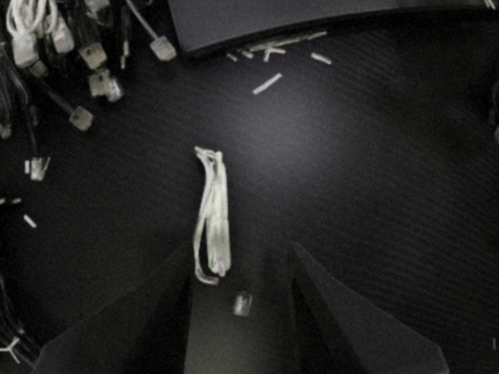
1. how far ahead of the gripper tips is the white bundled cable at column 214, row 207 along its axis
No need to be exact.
Around 3 cm.
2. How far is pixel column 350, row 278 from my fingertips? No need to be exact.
Around 9 cm.
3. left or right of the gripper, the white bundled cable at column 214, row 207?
Left.
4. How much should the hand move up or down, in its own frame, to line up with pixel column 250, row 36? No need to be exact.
8 cm up.
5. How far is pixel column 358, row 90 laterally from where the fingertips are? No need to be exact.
7 cm to the right.
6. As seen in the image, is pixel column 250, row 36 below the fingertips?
No.
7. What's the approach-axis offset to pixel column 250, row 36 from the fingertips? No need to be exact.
Around 8 cm.
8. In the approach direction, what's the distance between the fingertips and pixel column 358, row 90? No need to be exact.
Around 9 cm.
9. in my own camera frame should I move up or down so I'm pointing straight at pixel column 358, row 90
Up.
